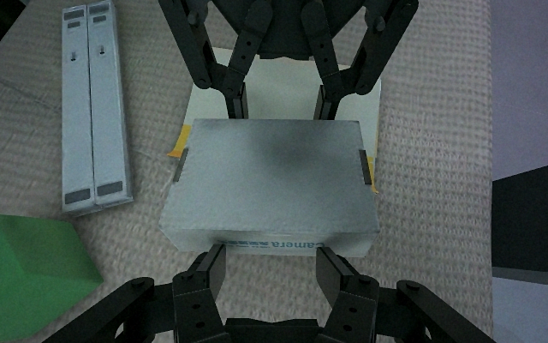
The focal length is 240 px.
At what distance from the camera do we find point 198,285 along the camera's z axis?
0.098m

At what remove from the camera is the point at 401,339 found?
0.097 m

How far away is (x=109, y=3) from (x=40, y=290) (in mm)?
319

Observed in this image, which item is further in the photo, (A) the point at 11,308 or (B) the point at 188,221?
(A) the point at 11,308

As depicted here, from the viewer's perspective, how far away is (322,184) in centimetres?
15.2

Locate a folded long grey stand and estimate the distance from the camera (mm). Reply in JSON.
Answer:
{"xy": [98, 60], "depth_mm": 269}

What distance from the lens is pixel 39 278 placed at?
172mm

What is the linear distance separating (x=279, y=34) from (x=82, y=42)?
274mm

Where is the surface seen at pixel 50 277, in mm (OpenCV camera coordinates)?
(-167, 79, 177)

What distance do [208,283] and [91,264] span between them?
174mm

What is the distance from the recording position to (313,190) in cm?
14.9

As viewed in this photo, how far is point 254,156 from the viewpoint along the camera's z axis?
166 mm

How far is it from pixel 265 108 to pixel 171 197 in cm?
14.8

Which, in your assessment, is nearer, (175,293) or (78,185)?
(175,293)

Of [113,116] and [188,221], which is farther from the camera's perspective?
[113,116]

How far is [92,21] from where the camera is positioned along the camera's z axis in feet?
0.936

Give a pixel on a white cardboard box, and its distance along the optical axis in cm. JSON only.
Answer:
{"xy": [251, 193], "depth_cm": 14.9}

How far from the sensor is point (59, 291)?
19.0 centimetres

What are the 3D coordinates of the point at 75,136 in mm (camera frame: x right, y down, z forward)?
(-201, -35, 241)
